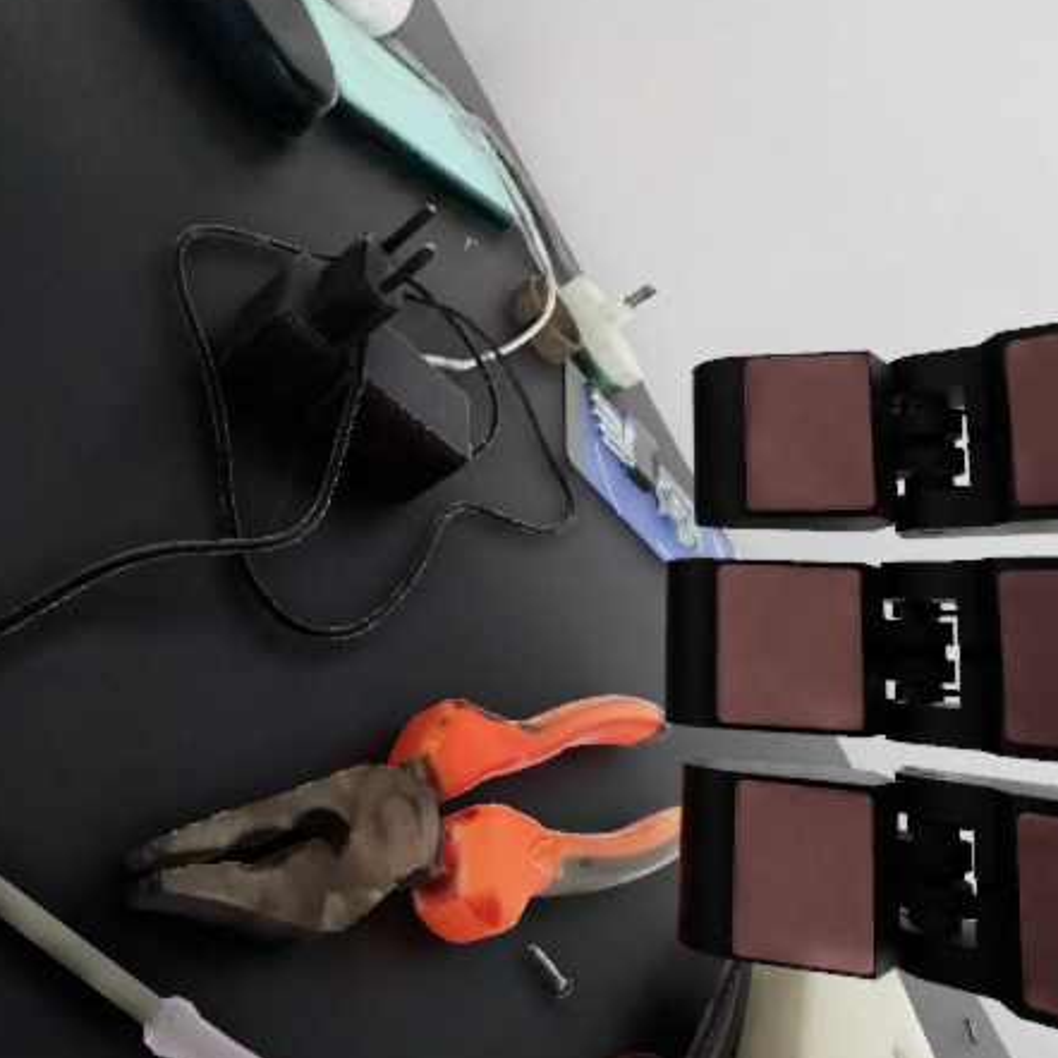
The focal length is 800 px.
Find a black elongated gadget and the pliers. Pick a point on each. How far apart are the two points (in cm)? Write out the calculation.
Black elongated gadget: pixel (228, 10), depth ≈ 29.4 cm
Pliers: pixel (357, 810), depth ≈ 17.1 cm
Offset across the image ≈ 25.6 cm
Depth offset = 29.4 − 17.1 = 12.3 cm
Distance = √(offset across the image² + depth offset²) = √(25.6² + 12.3²) = 28.4 cm
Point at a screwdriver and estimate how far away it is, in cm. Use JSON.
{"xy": [171, 1030], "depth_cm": 12.9}
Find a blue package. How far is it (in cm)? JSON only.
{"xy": [669, 513], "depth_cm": 48.0}
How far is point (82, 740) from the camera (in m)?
0.15
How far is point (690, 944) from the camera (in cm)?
11.8
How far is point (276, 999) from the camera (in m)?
0.15
